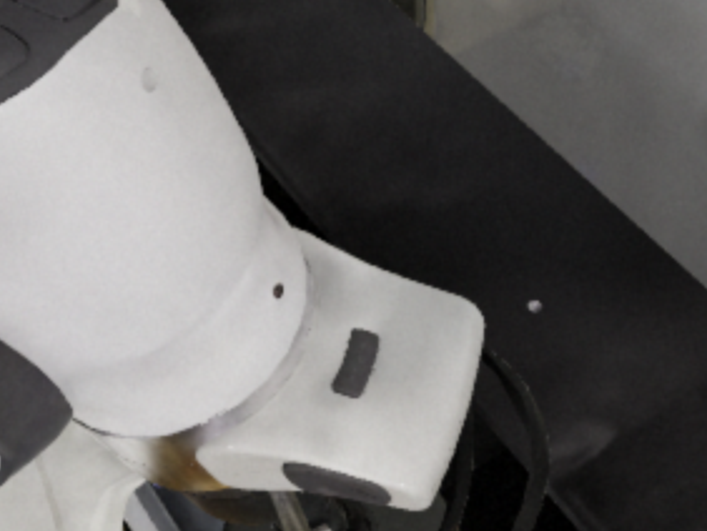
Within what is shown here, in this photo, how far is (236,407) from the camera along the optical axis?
29.9 cm

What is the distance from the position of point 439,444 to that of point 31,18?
164 mm

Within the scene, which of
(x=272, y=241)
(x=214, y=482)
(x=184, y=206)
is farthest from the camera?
(x=214, y=482)

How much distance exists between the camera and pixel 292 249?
0.31m

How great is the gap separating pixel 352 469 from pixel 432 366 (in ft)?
0.13

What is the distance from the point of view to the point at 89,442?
352 millimetres

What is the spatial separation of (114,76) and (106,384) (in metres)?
0.09

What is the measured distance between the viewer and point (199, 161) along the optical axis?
0.794ft

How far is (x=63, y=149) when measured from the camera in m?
0.21

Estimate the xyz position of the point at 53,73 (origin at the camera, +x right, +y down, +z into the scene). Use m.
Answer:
(-0.057, -0.036, 0.205)

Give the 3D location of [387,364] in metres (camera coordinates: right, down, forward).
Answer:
(0.010, 0.029, 0.315)

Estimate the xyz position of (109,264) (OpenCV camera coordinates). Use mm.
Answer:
(-53, 0, 233)

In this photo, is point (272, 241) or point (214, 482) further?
point (214, 482)

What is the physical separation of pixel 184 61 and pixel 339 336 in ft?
0.35

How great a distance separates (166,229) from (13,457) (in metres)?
0.07

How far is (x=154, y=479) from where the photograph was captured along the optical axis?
13.20 inches

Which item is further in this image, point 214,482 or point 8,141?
point 214,482

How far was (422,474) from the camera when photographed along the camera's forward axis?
0.30 metres

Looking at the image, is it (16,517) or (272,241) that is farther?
(16,517)

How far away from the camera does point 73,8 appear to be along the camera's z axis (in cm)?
21.2

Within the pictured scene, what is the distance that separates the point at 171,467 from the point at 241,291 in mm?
71

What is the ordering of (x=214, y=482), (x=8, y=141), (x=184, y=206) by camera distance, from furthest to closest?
1. (x=214, y=482)
2. (x=184, y=206)
3. (x=8, y=141)

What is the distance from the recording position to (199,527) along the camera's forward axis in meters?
0.98
